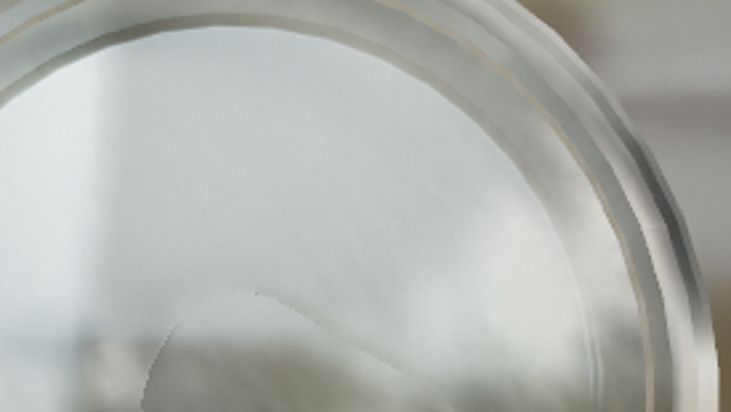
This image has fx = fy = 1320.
(1) At what distance from the camera does pixel (x=25, y=142) appear?
Solution: 9 cm
(2) Work out how far pixel (x=227, y=301) is from the camera's viewpoint.
Solution: 9 cm
(3) Distance of pixel (x=229, y=378) from the lens?
Solution: 9 cm
(4) Checking: how far is pixel (x=429, y=168) from pixel (x=25, y=142)?
Solution: 3 cm
(5) How far into the scene is pixel (x=86, y=352), counting from the camera?
Solution: 9 cm
(6) Pixel (x=463, y=75) is how far from the camera?
Solution: 9 cm
